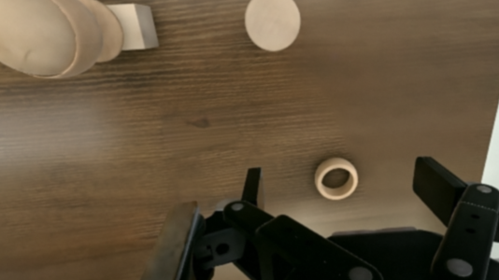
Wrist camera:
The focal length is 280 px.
The arm's lateral step to align the jaws with the wooden arch block is 12.9 cm left.
The separation between the fingertips and the wooden egg cup located at 105,30 measures 18.0 cm.
To aim the arm at the wooden cylinder, jog it 3.2 cm left and 8.3 cm up.
Aligning the claw with the wooden ring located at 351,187 in the tool frame takes 3.9 cm right and 6.5 cm down.
From the hand camera's perspective, the wooden arch block is offset from the gripper centerline by 7.8 cm up.
Aiming the end effector at point 149,107 requires, in the camera image, a move up.
